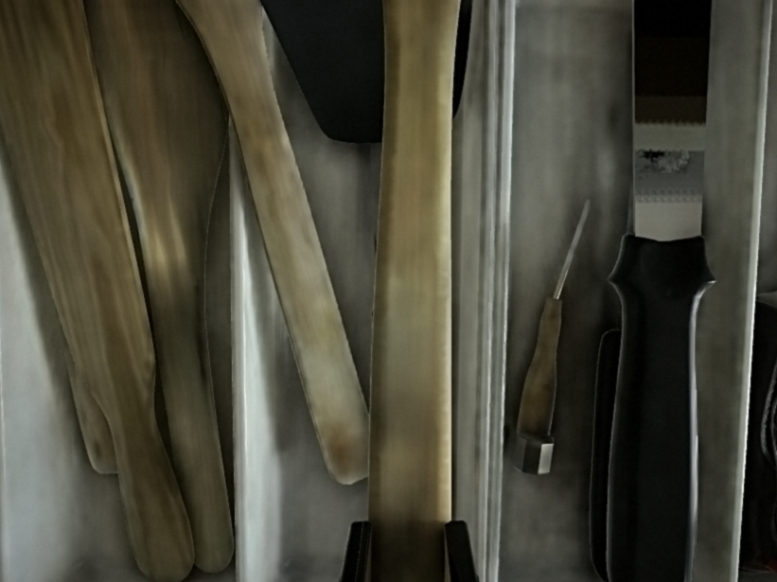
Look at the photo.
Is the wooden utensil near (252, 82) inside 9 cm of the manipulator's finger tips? no
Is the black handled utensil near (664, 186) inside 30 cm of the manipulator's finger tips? yes
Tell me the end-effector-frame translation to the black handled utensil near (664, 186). 8.9 cm to the right, 10.4 cm up and 5.4 cm forward
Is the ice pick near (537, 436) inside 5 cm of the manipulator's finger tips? no
